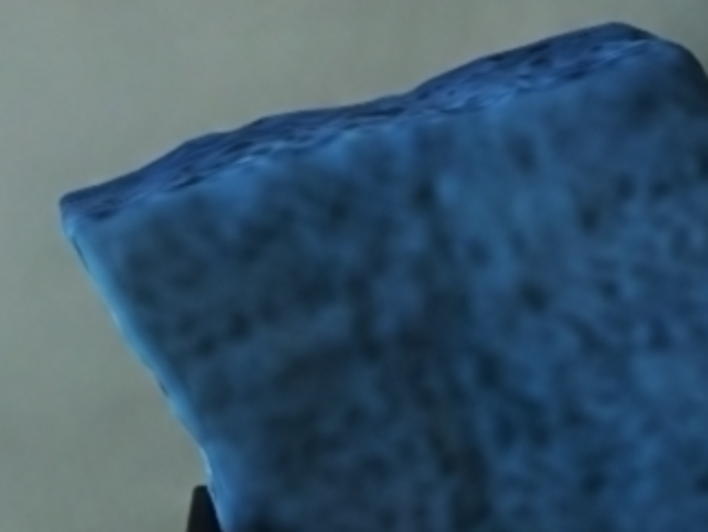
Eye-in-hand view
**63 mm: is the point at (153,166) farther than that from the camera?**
yes

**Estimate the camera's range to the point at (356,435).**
148 mm

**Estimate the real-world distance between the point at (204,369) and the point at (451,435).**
25 mm

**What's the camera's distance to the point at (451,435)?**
149 mm

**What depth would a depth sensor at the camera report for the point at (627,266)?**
146 mm

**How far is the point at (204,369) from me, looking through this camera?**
143 mm

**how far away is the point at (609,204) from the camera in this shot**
145 mm

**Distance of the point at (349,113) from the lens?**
151 mm

